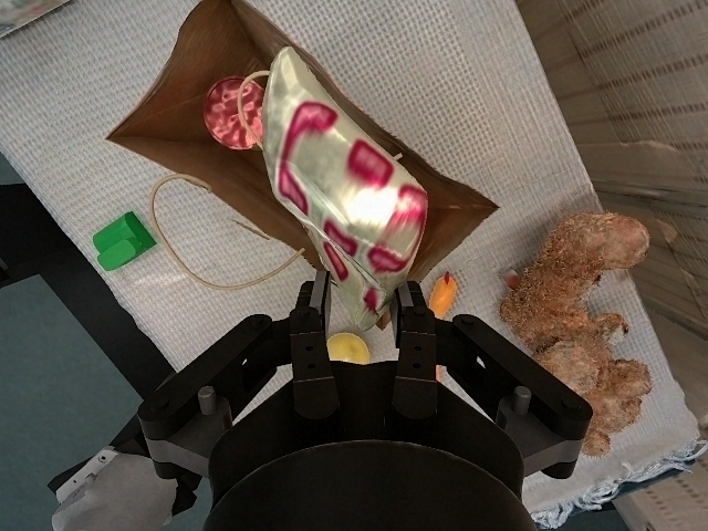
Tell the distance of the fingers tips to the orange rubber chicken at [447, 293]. 419 mm
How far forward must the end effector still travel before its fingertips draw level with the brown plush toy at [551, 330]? 277 mm
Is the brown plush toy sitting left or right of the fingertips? right
